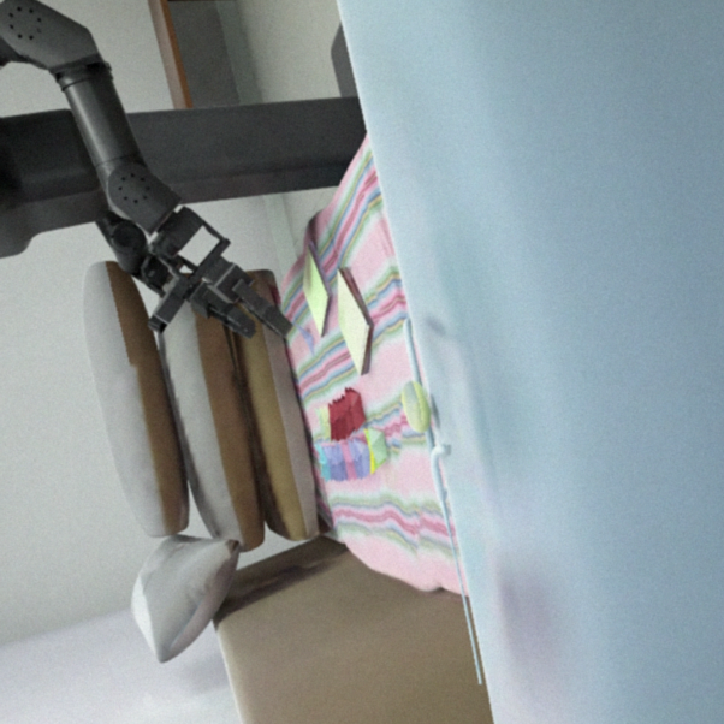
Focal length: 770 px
Q: From end to end, how long is the white brown cushion at (137, 381)?
(A) 1.26 m
(B) 0.38 m
(C) 0.69 m
(D) 0.21 m
A: C
Q: which of the white brown cushion at (137, 381) and the white cable at (443, 496) does the camera see from farther away
(A) the white cable
(B) the white brown cushion
A: B
Q: the depth at the grey pillow?
(A) 4.95 m
(B) 2.94 m
(C) 8.34 m
(D) 1.74 m
A: D
Q: For this image, determine the depth of the sheet at (310, 283).
(A) 1.61 m
(B) 3.01 m
A: A
